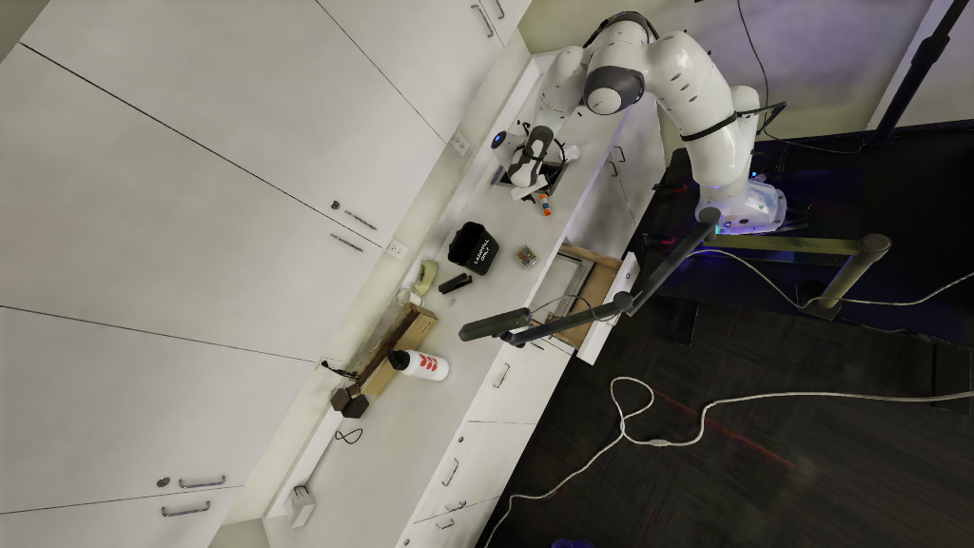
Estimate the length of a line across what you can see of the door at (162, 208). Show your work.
Real size ≈ 42.9 cm
Endpoints: (98, 322), (199, 144)
Size in pixels = √((199 - 98)² + (322 - 144)²) = 205 px
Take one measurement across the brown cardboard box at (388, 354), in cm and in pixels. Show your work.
Real size ≈ 49.0 cm
Endpoints: (355, 397), (425, 309)
Size in pixels = √((425 - 355)² + (397 - 309)²) = 112 px
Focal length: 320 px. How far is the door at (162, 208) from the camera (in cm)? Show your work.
Depth = focal length × real size / size in pixels = 320 × 42.9 / 205 = 67.0 cm
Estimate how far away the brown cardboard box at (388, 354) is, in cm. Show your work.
Depth = focal length × real size / size in pixels = 320 × 49.0 / 112 = 140.0 cm
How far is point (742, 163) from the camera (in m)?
0.702
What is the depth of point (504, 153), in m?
1.058
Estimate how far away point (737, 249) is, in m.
0.984
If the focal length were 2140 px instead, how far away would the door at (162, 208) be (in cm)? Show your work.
Depth = focal length × real size / size in pixels = 2140 × 42.9 / 205 = 447.8 cm
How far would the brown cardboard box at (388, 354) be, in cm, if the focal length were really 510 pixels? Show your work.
Depth = focal length × real size / size in pixels = 510 × 49.0 / 112 = 223.1 cm
